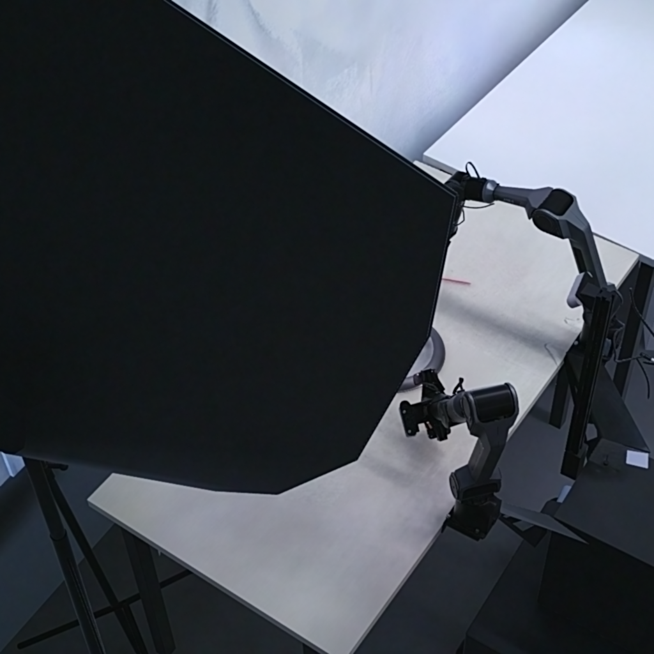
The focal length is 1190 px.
far object the spot at pixel (222, 329) vs the spot at pixel (303, 553):
The spot at pixel (303, 553)
depth of the spot at pixel (25, 248):
1.46 m
the spot at pixel (397, 462)/the spot at pixel (442, 156) farther from lens:
The spot at pixel (442, 156)
the spot at pixel (572, 552) distance from lens:
2.76 m
direct distance the spot at pixel (572, 552)–the spot at pixel (397, 462):
0.46 m
depth at the spot at pixel (637, 639):
2.85 m
line length the spot at pixel (637, 639) to the spot at pixel (25, 248):
1.97 m
